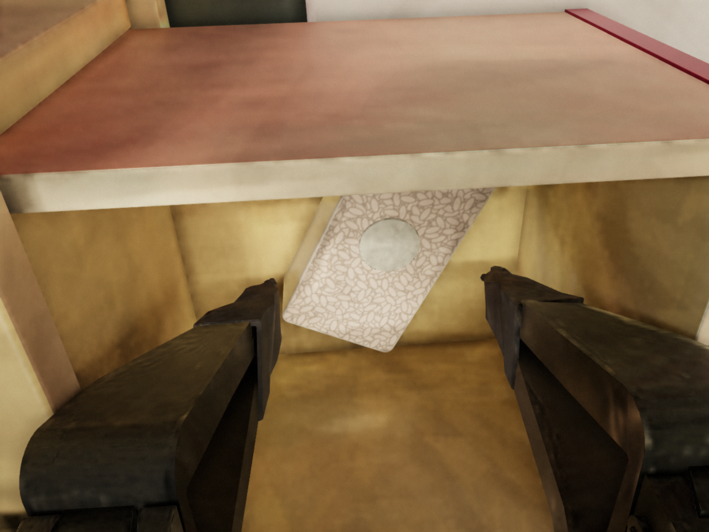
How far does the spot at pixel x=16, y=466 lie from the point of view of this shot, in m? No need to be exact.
About 0.09 meters
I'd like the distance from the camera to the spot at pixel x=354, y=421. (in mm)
About 181 millimeters
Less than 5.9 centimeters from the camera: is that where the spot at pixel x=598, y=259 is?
No
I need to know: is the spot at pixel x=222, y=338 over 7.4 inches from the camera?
No
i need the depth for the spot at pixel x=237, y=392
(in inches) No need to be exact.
About 5 inches
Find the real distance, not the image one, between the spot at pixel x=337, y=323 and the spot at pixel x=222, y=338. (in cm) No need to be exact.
About 7 centimeters
